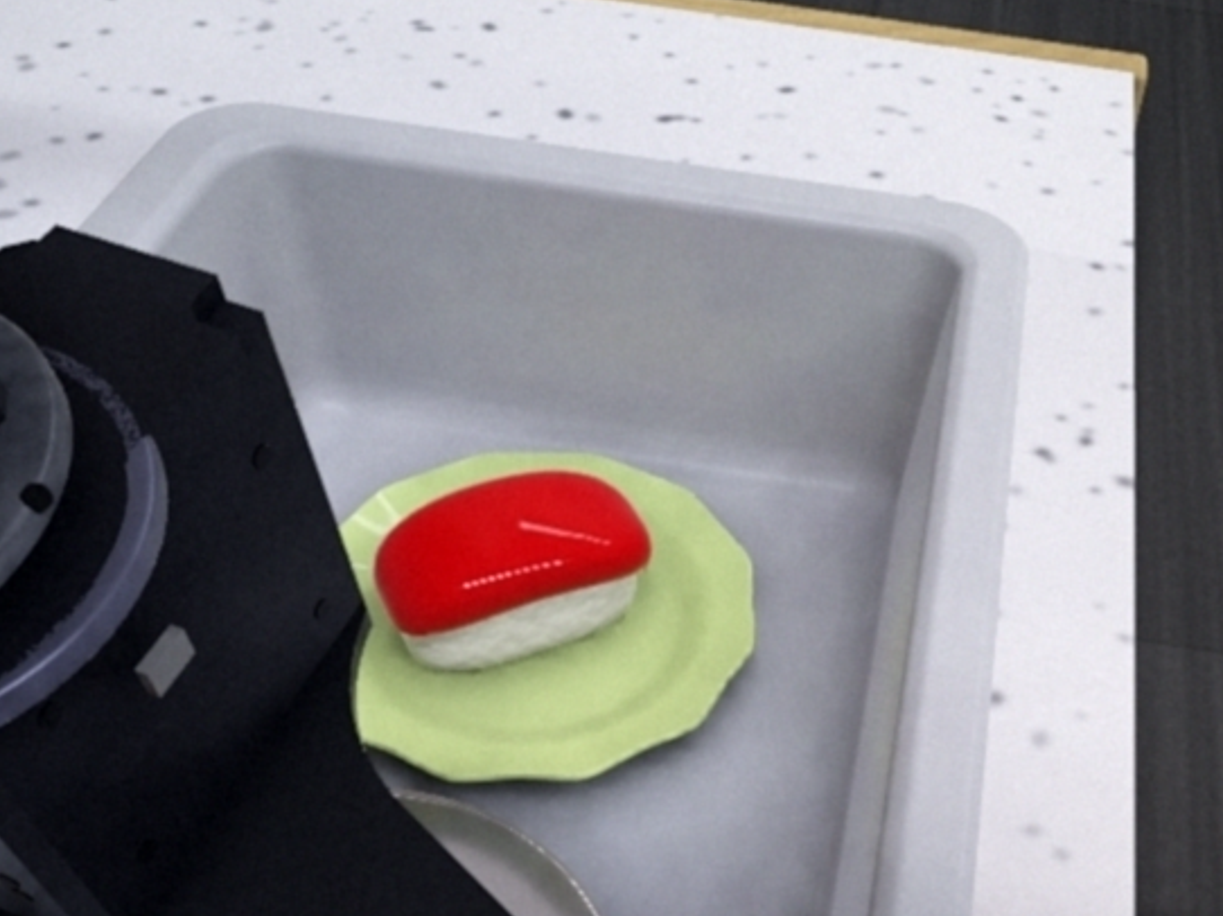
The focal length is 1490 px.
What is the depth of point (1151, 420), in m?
1.180
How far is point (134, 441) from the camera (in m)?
0.120
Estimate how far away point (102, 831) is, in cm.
13.2
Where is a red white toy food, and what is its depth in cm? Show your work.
Pixel: (486, 596)
Endpoints: (383, 608), (642, 522)
Apparent size = sqrt((642 - 383)^2 + (608 - 522)^2) = 273 px
Physical size: about 5.4 cm
Distance = focal length * physical size / apparent size = 1490 * 5.4 / 273 = 29.5 cm
